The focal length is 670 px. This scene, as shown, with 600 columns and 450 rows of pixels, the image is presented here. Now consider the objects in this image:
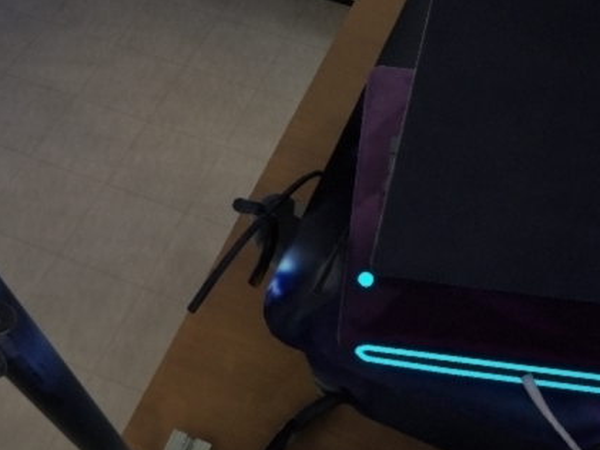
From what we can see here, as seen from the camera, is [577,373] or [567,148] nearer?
[567,148]

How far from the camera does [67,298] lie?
1.583m

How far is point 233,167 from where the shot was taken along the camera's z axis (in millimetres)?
1798

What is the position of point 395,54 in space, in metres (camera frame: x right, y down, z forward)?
(0.091, -0.162, 0.639)

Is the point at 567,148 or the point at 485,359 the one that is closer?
the point at 567,148

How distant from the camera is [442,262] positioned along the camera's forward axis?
16.38 inches

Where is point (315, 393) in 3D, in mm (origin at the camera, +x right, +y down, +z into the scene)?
(16, 168, 665)

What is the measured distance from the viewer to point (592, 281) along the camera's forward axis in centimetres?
41.0

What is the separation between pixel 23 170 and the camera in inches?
69.74

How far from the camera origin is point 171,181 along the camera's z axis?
176.7 centimetres

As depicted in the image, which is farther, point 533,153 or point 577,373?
point 577,373

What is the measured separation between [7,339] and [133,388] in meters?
1.262

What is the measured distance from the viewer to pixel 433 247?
0.402 metres

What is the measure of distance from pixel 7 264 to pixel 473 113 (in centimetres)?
154.4

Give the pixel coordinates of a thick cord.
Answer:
(312, 410)

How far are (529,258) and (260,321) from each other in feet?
1.195

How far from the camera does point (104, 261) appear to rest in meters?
1.638

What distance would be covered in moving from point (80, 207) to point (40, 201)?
10.3cm
